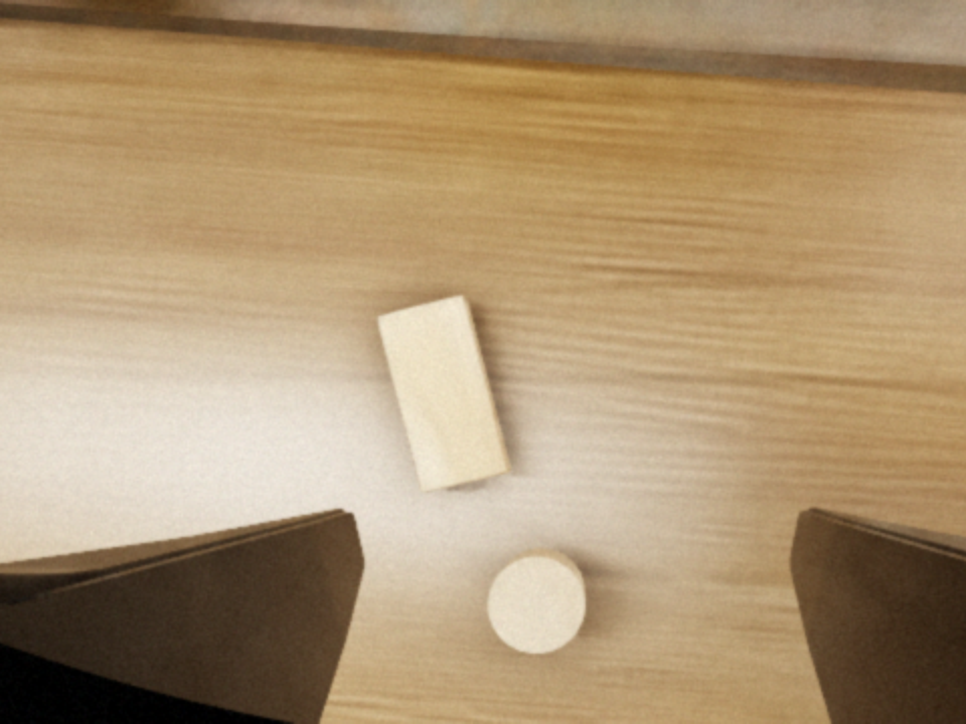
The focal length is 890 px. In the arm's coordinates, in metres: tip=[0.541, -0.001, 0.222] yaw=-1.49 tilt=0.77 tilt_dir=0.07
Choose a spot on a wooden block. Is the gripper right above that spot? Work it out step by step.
Wooden block: at (465, 433)
Spot straight below the gripper: (577, 496)
Offset right in the image ≈ -0.036 m
Offset up in the image ≈ 0.021 m
Image right, in the arm's axes = (cos(yaw), sin(yaw)) = (cos(-1.49), sin(-1.49)) = (0.081, -0.997)
Image up, in the arm's axes = (-sin(yaw), cos(yaw)) = (0.997, 0.081)
Move = offset right · image right + offset up · image up = -0.036 · (0.081, -0.997) + 0.021 · (0.997, 0.081) = (0.018, 0.038) m
Target = tip + move = (0.541, -0.001) + (0.018, 0.038) = (0.559, 0.037) m
Length of the move = √(0.018² + 0.038²) = 0.042 m
Lined up (within 0.02 m)? 0.042 ≥ 0.02, so no
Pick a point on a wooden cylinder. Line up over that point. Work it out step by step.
Wooden cylinder: at (544, 592)
Spot straight below the gripper: (577, 496)
Offset right in the image ≈ -0.010 m
Offset up in the image ≈ -0.027 m
Image right, in the arm's axes = (cos(yaw), sin(yaw)) = (cos(-1.49), sin(-1.49)) = (0.081, -0.997)
Image up, in the arm's axes = (-sin(yaw), cos(yaw)) = (0.997, 0.081)
Move = offset right · image right + offset up · image up = -0.010 · (0.081, -0.997) + (-0.027) · (0.997, 0.081) = (-0.028, 0.008) m
Target = tip + move = (0.541, -0.001) + (-0.028, 0.008) = (0.513, 0.007) m
Length of the move = √((-0.028)² + 0.008²) = 0.029 m
Lined up before the move (within 0.02 m)? 0.029 ≥ 0.02, so no
